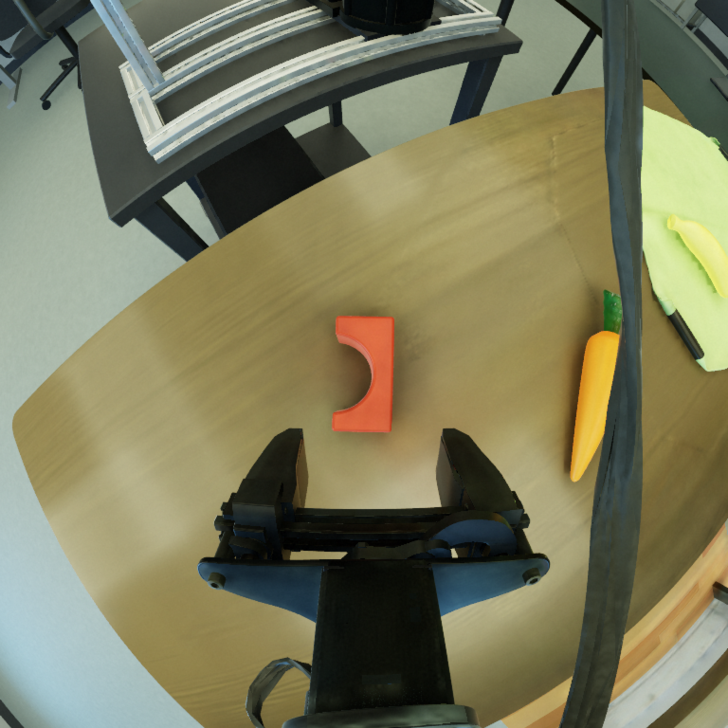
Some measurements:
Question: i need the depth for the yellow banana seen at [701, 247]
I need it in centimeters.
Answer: around 19.9cm

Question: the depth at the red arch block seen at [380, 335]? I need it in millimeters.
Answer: around 180mm

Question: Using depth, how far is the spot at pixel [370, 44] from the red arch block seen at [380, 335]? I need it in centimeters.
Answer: around 27.3cm

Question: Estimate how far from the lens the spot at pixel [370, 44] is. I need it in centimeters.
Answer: around 22.8cm

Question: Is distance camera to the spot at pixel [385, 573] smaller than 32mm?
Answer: no

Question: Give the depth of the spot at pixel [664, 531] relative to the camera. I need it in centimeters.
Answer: around 19.8cm

